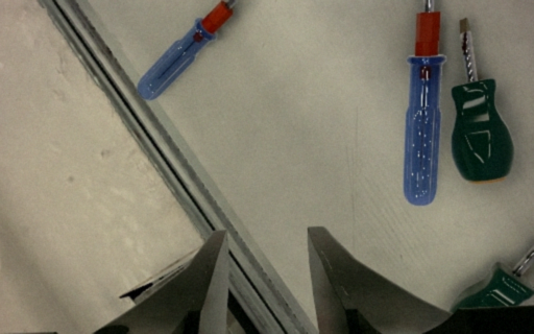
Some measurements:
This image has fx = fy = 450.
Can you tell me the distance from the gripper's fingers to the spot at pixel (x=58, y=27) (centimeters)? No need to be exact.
The fingertips are 35 centimeters from the spot at pixel (x=58, y=27).
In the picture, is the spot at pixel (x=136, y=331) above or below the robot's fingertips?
The spot at pixel (x=136, y=331) appears below the robot's fingertips in the picture.
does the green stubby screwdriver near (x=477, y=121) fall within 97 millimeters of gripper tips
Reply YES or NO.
NO.
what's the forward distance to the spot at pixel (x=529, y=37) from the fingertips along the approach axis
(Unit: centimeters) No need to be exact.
About 14 centimeters, forward only.
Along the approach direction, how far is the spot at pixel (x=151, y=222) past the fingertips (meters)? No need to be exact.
I'd say 0.16 meters.
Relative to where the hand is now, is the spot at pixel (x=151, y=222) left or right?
Confirmed: left.
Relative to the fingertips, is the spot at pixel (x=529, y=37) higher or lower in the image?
The spot at pixel (x=529, y=37) is higher in the image.
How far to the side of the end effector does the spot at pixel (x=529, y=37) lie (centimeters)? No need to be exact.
Something like 16 centimeters right.
